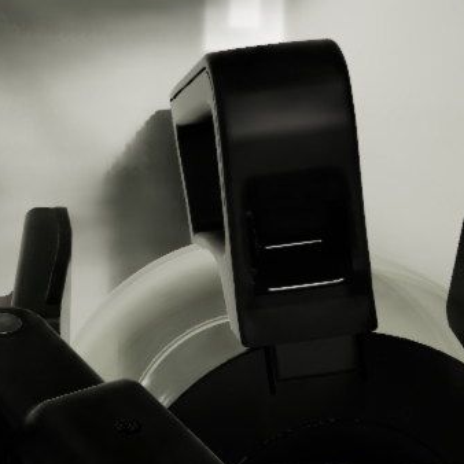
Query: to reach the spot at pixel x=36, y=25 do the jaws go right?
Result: no
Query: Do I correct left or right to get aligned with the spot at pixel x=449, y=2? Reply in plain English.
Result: I'm going with right.
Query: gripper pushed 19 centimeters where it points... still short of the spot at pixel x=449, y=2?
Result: no
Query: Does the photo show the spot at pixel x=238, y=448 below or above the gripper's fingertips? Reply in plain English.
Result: In the photo, the spot at pixel x=238, y=448 is below the gripper's fingertips.
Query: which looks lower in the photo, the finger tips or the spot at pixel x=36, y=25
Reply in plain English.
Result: In the photo, the finger tips appear lower than the spot at pixel x=36, y=25.
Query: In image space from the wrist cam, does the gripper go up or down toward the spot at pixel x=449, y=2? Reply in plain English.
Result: Move up in the image.
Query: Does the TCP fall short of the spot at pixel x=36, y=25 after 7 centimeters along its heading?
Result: yes
